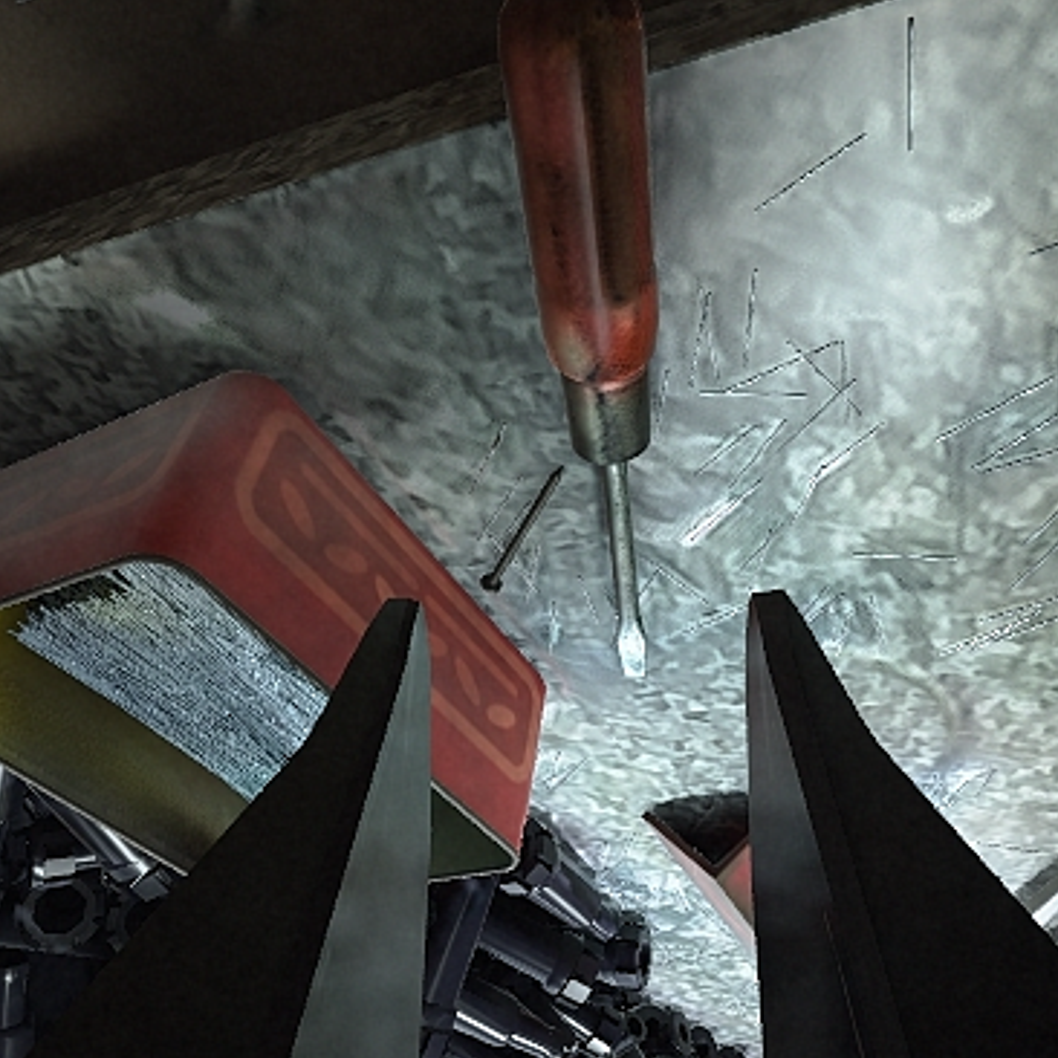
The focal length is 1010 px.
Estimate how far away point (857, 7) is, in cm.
14.4
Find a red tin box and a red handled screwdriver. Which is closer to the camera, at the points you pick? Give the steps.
Red tin box: at (244, 510), depth ≈ 18.5 cm
Red handled screwdriver: at (611, 281), depth ≈ 15.8 cm
Compare the depths: 15.8 < 18.5
Answer: red handled screwdriver
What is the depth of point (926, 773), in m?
0.293
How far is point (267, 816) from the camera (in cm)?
10.0
